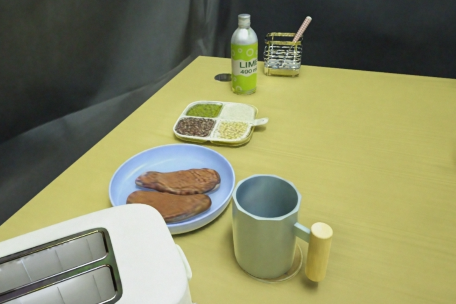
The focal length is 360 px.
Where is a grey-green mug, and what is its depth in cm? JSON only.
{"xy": [258, 212], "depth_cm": 49.7}
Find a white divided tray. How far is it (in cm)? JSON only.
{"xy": [210, 125], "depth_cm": 75.9}
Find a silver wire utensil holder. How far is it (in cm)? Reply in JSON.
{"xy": [290, 64], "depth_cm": 104.3}
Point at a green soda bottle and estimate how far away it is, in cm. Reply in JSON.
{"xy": [249, 39], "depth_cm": 84.6}
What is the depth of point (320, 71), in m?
1.02
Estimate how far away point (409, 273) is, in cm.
45.2
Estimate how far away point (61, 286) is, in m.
0.29
